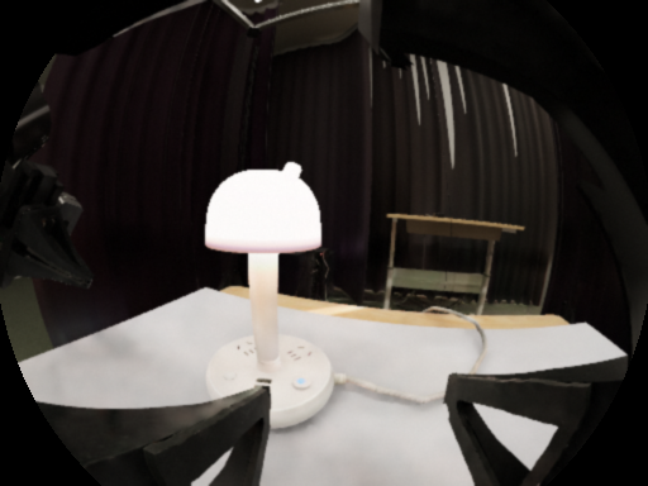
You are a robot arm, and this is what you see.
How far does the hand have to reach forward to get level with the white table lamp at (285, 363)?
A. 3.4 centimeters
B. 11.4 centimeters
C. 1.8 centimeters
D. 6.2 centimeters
B
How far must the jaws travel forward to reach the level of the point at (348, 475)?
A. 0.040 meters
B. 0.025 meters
B
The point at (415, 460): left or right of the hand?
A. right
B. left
A
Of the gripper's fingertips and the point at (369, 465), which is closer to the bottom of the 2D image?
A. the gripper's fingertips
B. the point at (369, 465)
B
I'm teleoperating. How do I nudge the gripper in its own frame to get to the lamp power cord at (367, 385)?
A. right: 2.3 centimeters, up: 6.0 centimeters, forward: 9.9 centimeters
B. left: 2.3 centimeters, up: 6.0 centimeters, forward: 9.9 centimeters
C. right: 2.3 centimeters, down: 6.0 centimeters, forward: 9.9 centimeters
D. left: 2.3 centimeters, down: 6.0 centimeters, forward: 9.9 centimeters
C
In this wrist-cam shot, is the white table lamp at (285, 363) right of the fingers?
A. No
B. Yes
A
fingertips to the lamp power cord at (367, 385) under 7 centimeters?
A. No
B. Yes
A
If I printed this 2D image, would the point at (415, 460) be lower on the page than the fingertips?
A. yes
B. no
A
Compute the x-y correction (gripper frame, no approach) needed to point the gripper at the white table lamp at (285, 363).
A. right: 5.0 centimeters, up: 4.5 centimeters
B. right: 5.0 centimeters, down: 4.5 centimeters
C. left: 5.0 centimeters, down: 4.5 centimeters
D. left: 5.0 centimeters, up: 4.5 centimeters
C
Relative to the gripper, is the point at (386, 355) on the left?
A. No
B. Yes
A
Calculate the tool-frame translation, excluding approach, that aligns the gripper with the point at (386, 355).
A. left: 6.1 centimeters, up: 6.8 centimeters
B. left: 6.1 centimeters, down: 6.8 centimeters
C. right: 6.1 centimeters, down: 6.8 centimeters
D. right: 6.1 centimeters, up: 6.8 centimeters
C
